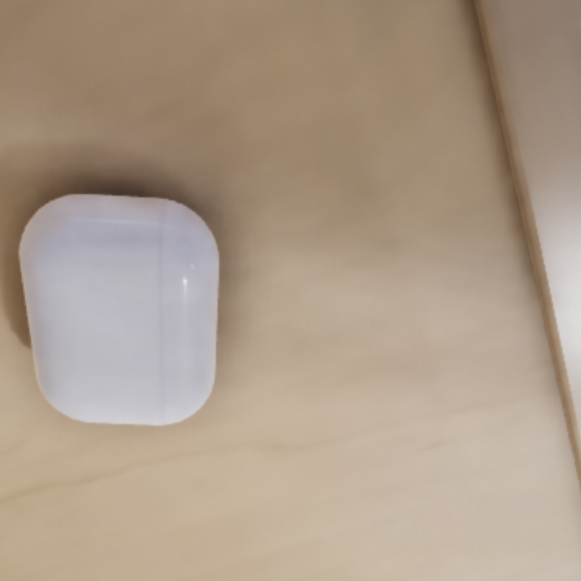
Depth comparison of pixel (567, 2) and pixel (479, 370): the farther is pixel (479, 370).
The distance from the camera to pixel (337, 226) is 6.9 inches.
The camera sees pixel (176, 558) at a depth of 9.2 inches.
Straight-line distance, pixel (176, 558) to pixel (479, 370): 4.6 inches.
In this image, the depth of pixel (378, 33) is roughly 6.1 inches.
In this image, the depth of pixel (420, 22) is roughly 6.1 inches.
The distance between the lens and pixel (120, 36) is 6.0 inches.
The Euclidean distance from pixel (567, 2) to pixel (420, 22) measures 1.1 inches.
